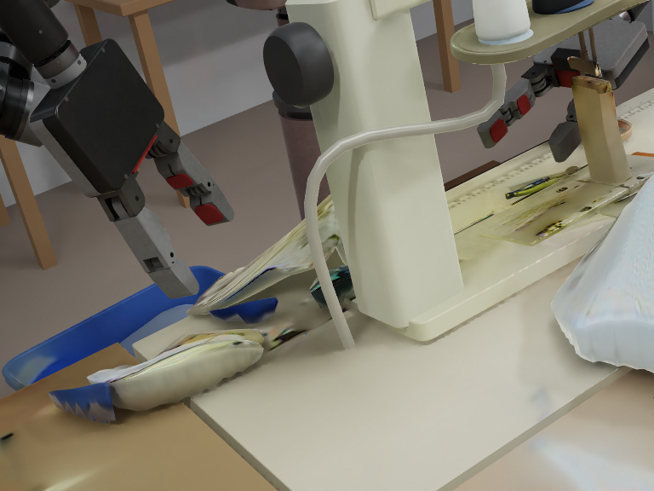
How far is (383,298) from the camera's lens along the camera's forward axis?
112.9 cm

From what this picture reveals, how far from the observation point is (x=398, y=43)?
41.14 inches

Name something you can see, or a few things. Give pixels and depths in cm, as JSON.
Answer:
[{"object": "blue white curved sheet", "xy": [90, 402], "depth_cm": 109.1}, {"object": "slender blue green utensil", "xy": [519, 192], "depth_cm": 140.3}, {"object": "blue strip", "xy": [266, 305], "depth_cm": 120.6}]

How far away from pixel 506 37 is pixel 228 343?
0.450m

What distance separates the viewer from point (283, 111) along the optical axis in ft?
5.363

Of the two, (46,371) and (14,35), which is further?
(46,371)

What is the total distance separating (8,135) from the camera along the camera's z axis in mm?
1155

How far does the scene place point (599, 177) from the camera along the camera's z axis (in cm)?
136.4

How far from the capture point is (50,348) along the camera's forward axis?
237.8 cm

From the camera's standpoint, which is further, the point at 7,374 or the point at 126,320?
the point at 126,320

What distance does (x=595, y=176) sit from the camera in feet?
4.489

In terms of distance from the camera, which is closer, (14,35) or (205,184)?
(14,35)

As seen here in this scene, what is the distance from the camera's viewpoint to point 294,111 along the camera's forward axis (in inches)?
61.35

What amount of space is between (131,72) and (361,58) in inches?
10.27

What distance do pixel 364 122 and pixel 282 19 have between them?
1.805ft

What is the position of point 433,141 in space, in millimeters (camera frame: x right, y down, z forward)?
(121, -117, 1101)

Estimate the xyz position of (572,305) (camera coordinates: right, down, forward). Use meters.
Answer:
(0.263, 0.064, 1.045)

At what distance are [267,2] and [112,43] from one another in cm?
41.9
